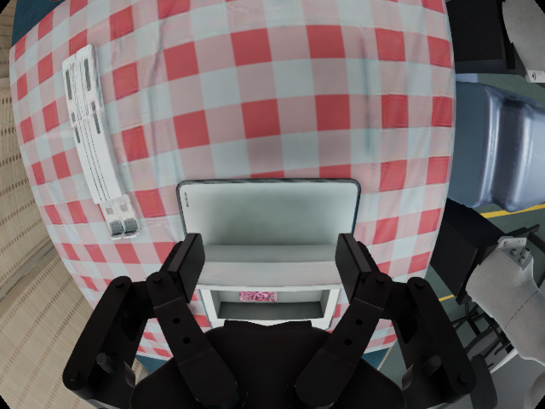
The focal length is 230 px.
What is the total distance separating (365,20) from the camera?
18.5cm

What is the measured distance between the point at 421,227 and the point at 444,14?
12.50 inches

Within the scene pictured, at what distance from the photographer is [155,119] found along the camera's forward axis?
0.233 meters

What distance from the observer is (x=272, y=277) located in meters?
0.175

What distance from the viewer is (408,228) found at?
0.299 metres

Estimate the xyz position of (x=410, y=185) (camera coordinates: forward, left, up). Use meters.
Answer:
(0.270, -0.187, 0.026)

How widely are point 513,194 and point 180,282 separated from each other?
1.713 feet

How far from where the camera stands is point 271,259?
0.273 meters

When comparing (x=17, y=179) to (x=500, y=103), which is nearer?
(x=500, y=103)

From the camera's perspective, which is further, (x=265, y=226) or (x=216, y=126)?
(x=265, y=226)

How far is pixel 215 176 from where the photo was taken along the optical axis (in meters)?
0.265

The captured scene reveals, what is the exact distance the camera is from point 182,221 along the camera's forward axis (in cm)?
28.5

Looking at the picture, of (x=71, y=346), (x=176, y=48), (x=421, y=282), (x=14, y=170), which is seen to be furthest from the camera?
(x=71, y=346)

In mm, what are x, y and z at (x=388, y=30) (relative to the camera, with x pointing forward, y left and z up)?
(188, -135, 203)

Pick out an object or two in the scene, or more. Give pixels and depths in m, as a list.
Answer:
- white folding stand (82,89): 0.195 m
- white board (257,210): 0.280 m

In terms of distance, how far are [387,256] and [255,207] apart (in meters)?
0.218

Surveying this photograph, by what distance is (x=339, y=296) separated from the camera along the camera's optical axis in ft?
1.162

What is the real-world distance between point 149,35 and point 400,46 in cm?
29.5
